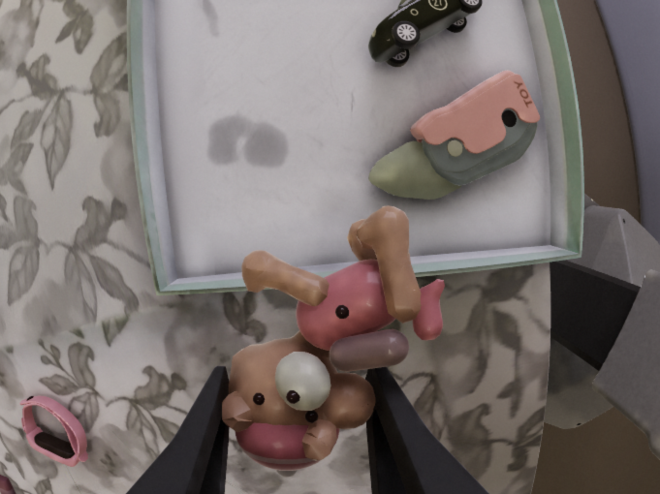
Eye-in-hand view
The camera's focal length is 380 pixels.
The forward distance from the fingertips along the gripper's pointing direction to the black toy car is 12.1 cm.
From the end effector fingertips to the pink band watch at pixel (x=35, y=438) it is 25.6 cm.
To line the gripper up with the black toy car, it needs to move 4.5 cm to the right.
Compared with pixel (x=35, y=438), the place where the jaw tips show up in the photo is higher.
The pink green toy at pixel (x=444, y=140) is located 13.6 cm from the end effector's fingertips.
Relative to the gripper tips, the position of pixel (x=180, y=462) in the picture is lower.
